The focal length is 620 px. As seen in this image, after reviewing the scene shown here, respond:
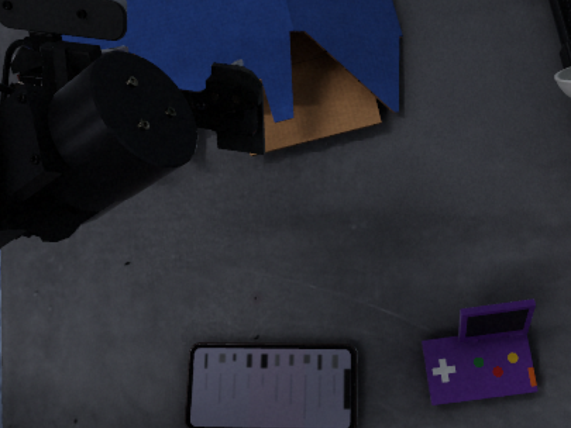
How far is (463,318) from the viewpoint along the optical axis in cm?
49.2

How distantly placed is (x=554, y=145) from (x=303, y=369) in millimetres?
317

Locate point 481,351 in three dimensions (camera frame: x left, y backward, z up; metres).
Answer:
(-0.173, -0.527, -0.121)

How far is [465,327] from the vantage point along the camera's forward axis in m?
0.505

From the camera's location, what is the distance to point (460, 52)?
0.611 m

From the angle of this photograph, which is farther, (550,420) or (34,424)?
(34,424)

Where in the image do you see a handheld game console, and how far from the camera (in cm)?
[502, 334], 52.0 cm

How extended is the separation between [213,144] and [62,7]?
0.294 m

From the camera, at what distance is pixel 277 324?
1.898ft

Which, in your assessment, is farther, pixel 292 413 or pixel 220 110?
pixel 292 413

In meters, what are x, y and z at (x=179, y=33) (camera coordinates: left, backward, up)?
(0.096, -0.592, 0.168)

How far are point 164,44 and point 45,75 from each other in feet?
0.813

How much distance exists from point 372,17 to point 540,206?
247 millimetres

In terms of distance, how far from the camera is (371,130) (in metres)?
0.607

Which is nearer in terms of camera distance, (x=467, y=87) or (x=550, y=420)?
(x=550, y=420)

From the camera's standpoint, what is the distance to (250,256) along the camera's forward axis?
0.598 meters

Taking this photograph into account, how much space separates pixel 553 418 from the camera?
0.517m

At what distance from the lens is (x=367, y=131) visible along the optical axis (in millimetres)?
608

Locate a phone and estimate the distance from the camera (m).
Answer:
(288,406), 0.550 m
